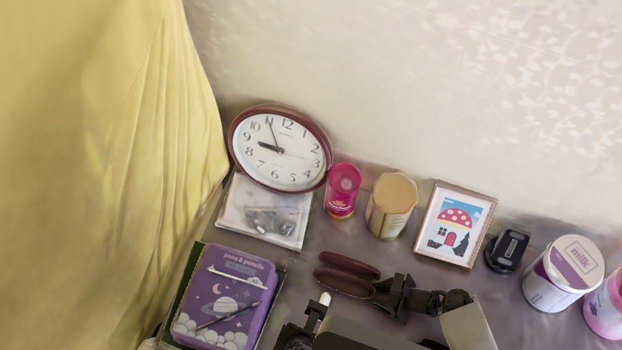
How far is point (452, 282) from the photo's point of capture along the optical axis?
1.57 m

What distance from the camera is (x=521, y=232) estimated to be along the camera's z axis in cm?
152.3

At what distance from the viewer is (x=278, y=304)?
1.53 metres

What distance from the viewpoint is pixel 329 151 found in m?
1.50

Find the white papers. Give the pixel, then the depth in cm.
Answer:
(245, 216), 159.5 cm

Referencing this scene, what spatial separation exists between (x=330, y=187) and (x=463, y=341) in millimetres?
460

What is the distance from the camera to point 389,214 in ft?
4.87

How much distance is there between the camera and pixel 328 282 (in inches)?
61.26

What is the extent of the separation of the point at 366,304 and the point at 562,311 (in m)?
0.48

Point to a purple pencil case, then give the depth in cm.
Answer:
(213, 291), 144.6 cm

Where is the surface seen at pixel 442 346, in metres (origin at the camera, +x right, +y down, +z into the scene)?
(0.297, 0.387, 1.450)

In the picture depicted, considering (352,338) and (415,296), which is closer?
(352,338)

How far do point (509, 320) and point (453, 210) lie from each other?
0.30 m

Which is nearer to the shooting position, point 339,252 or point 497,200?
point 497,200

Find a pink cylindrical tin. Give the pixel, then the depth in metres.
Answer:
[343, 207], 1.577 metres

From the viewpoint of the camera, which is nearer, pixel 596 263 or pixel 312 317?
pixel 312 317

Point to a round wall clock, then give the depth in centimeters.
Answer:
(266, 147), 155.7 centimeters

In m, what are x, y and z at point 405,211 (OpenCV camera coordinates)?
(0.219, 0.084, 1.482)

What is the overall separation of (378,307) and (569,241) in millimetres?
460

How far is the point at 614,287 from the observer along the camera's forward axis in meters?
1.40

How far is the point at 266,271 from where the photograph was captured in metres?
1.48
